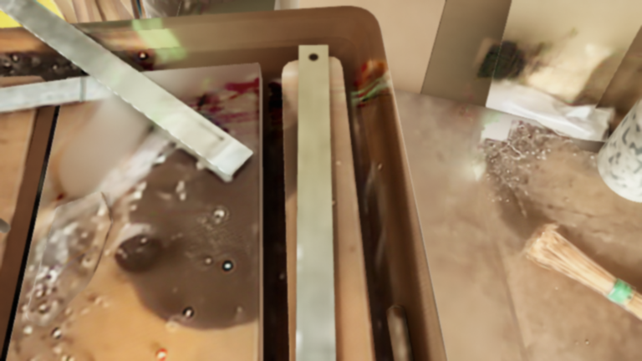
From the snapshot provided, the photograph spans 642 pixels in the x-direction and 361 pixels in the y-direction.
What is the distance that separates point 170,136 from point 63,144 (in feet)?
0.22

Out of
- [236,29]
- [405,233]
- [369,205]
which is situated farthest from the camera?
[236,29]

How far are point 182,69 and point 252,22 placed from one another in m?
0.06

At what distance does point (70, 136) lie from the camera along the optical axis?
1.075 feet

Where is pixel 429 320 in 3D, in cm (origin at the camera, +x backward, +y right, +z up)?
(-27.7, 5.7, -7.3)

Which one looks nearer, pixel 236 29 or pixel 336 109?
pixel 336 109

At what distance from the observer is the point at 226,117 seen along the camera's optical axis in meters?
0.33

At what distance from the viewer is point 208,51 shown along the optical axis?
0.38m

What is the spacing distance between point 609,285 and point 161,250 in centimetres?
100.9

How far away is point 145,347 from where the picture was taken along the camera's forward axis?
0.885 feet

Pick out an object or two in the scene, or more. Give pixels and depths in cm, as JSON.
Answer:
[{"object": "long silver strip", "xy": [211, 136], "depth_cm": 32.2}, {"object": "straw broom", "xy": [560, 254], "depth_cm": 106.8}, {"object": "metal strip", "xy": [312, 191], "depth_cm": 30.5}]

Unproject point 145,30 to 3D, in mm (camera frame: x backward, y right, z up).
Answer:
(-371, -124, 106)

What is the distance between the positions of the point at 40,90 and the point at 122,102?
0.05m

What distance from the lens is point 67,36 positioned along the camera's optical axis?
361mm

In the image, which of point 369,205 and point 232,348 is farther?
point 369,205

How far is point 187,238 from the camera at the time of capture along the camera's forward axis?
297 millimetres

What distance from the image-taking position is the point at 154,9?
505mm

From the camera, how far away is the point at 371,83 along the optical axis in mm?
354
